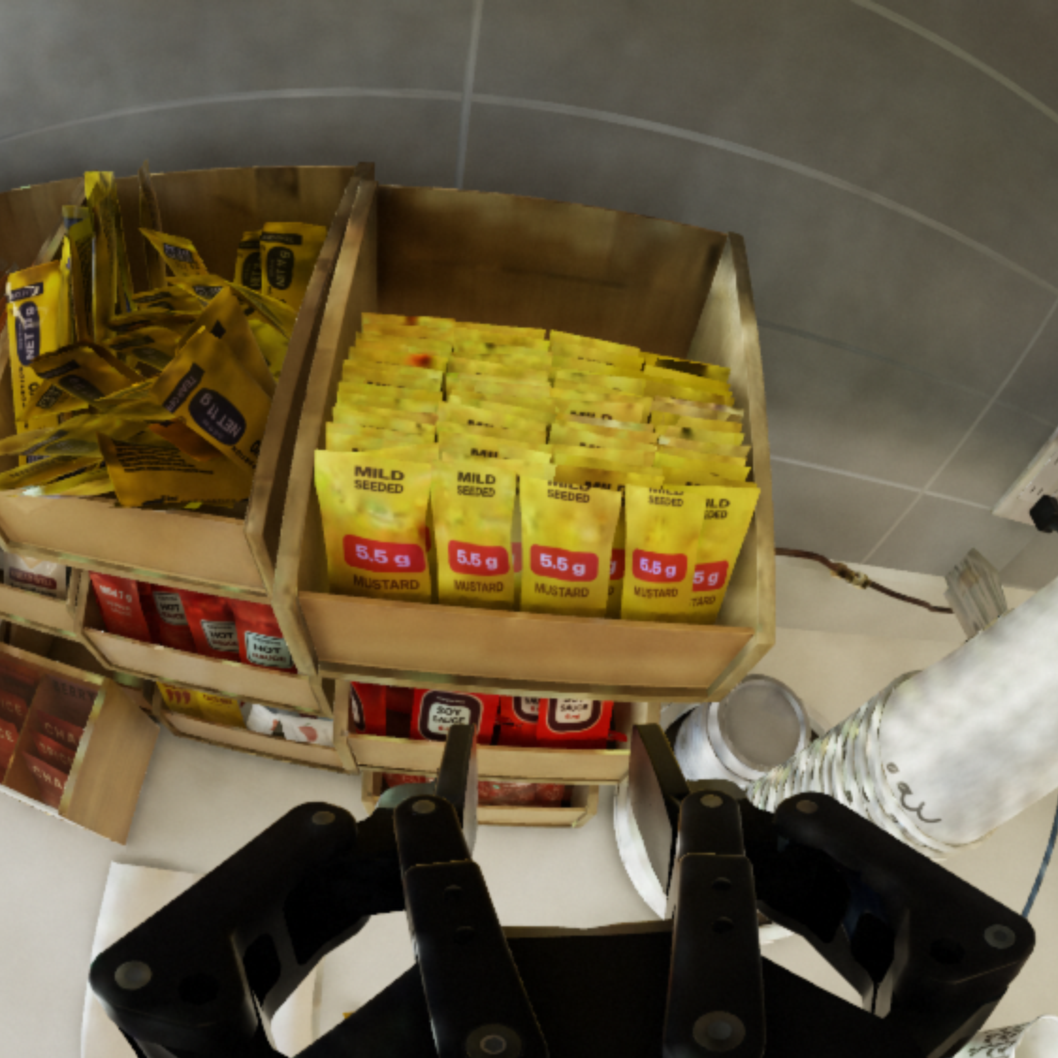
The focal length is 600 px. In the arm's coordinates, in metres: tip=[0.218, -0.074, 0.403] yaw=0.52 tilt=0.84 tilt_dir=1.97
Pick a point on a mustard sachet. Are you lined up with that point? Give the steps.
Mustard sachet: at (560, 545)
Spot straight below the gripper: (476, 875)
Offset right in the image ≈ 0.004 m
Offset up in the image ≈ 0.068 m
Image right, in the arm's axes = (cos(yaw), sin(yaw)) = (cos(0.52), sin(0.52)) = (0.868, 0.497)
Image up, in the arm's axes = (-sin(yaw), cos(yaw)) = (-0.497, 0.868)
Move = offset right · image right + offset up · image up = 0.004 · (0.868, 0.497) + 0.068 · (-0.497, 0.868) = (-0.030, 0.061) m
Target = tip + move = (0.218, -0.074) + (-0.030, 0.061) = (0.188, -0.013) m
Distance to move = √((-0.030)² + 0.061²) = 0.068 m
Lined up (within 0.02 m)? 0.068 ≥ 0.02, so no
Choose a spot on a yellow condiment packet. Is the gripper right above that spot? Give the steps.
Yellow condiment packet: at (213, 413)
Spot straight below the gripper: (476, 875)
Offset right in the image ≈ -0.113 m
Offset up in the image ≈ 0.091 m
Image right, in the arm's axes = (cos(yaw), sin(yaw)) = (cos(0.52), sin(0.52)) = (0.868, 0.497)
Image up, in the arm's axes = (-sin(yaw), cos(yaw)) = (-0.497, 0.868)
Move = offset right · image right + offset up · image up = -0.113 · (0.868, 0.497) + 0.091 · (-0.497, 0.868) = (-0.143, 0.023) m
Target = tip + move = (0.218, -0.074) + (-0.143, 0.023) = (0.075, -0.051) m
Distance to move = √((-0.143)² + 0.023²) = 0.145 m
Lined up (within 0.02 m)? 0.145 ≥ 0.02, so no
